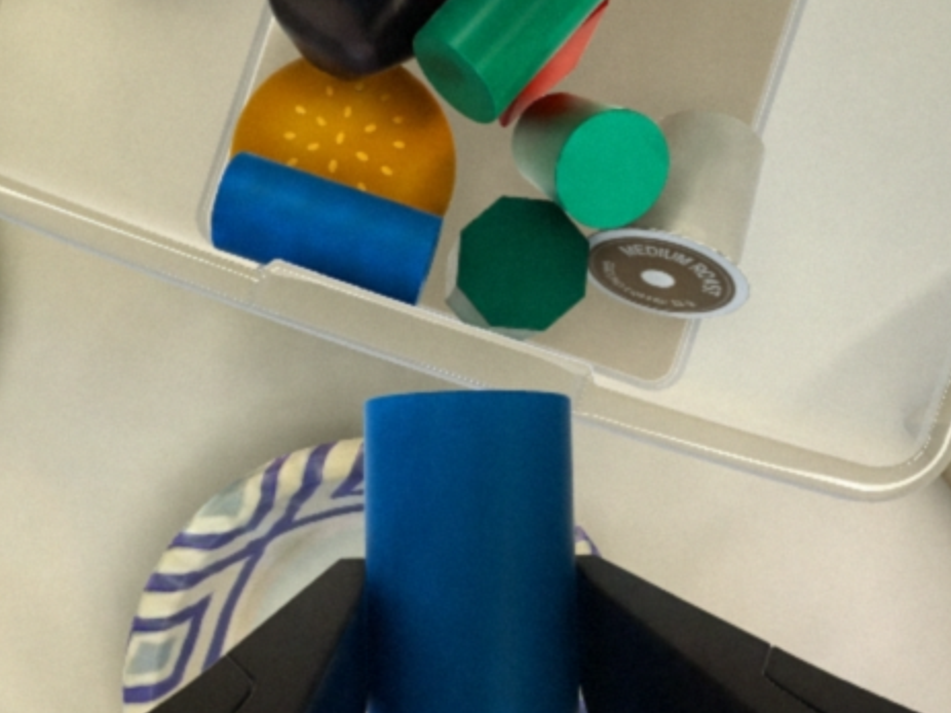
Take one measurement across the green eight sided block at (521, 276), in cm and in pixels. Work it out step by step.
Physical span ≈ 3.8 cm
Opposite edges: (473, 220), (558, 320)
Span in the image = √((558 - 473)² + (320 - 220)²) = 131 px
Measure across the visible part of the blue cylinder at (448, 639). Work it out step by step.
Physical span ≈ 2.7 cm
Opposite edges: (367, 641), (576, 638)
Span in the image = √((576 - 367)² + (641 - 638)²) = 209 px
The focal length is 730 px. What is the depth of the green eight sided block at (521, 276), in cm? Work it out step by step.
Depth = focal length · physical span / span in the image = 730 · 3.8 / 131 = 21.2 cm
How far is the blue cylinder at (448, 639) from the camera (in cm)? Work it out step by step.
Depth = focal length · physical span / span in the image = 730 · 2.7 / 209 = 9.4 cm
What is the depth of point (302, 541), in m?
0.239
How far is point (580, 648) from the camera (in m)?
0.098
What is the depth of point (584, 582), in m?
0.096
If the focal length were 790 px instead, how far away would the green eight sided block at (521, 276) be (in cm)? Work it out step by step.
Depth = focal length · physical span / span in the image = 790 · 3.8 / 131 = 22.9 cm
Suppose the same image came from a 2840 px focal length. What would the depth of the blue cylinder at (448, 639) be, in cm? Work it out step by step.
Depth = focal length · physical span / span in the image = 2840 · 2.7 / 209 = 36.7 cm
